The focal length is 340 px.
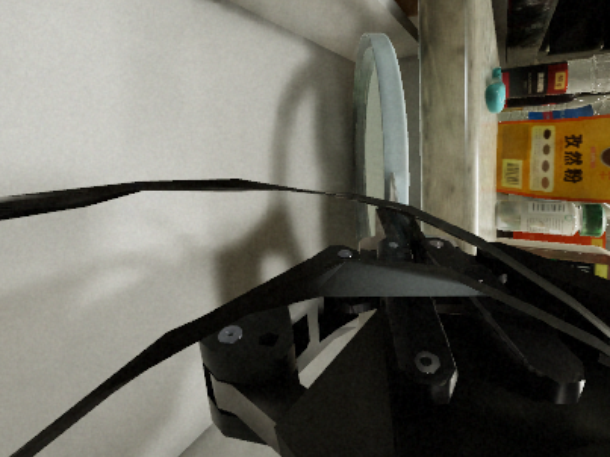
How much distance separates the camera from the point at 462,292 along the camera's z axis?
0.071 meters

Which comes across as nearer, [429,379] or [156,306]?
[429,379]

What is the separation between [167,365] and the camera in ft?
0.588

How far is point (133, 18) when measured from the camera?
5.49 inches

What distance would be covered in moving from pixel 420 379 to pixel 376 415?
0.011m

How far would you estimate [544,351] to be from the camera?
2.80 inches

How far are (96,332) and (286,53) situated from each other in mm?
202

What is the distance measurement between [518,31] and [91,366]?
511 millimetres

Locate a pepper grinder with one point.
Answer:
(568, 76)

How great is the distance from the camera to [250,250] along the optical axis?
0.730 ft

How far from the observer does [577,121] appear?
1.365 feet

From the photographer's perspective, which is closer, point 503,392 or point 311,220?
point 503,392

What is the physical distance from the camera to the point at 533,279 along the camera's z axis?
7.6cm

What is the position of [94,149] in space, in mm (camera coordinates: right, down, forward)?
(-82, -33, 135)

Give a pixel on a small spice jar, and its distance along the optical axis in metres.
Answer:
(529,215), 0.409 metres

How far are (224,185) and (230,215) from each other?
0.432 ft

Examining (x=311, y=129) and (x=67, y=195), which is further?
(x=311, y=129)

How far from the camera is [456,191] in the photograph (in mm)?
202

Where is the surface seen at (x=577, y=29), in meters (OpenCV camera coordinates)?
(0.442, -0.324, 0.477)
